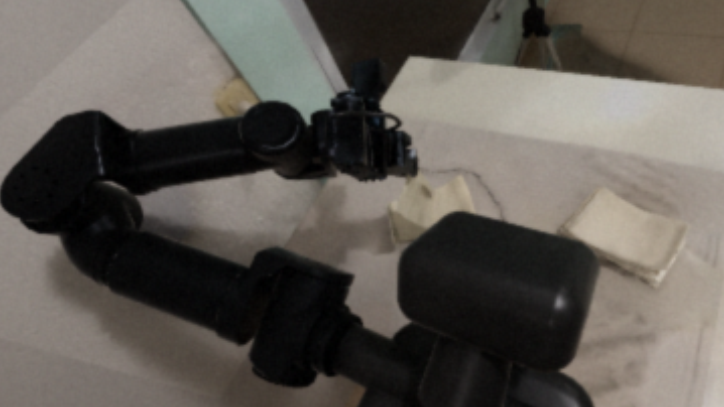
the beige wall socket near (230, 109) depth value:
98.9 cm
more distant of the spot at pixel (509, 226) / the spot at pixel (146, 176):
The spot at pixel (146, 176)
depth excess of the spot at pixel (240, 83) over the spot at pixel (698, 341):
33.6 cm
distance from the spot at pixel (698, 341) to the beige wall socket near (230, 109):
101.8 cm
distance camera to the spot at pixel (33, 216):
50.7 cm
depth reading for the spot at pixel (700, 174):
81.3 cm
